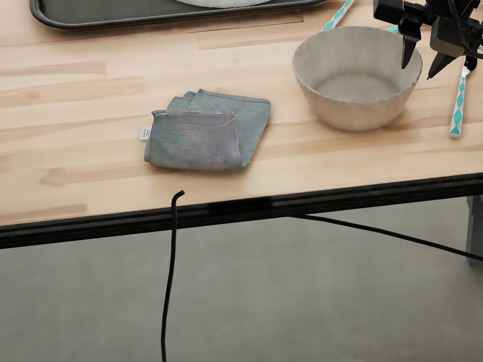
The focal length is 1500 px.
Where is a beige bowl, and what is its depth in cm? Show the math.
Location: (346, 82)
Endpoints: (296, 78), (418, 78)
Apparent size = 418 - 296 = 122 px
Actual size: about 16.1 cm
Depth = focal length * actual size / apparent size = 1500 * 16.1 / 122 = 198.0 cm
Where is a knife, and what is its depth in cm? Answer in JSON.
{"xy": [456, 126], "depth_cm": 191.6}
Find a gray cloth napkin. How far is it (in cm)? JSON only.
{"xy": [194, 136], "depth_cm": 184.0}
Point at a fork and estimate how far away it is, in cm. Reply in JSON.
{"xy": [348, 4], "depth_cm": 213.0}
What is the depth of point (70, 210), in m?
1.803
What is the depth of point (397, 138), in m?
1.912
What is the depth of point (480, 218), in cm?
285.2
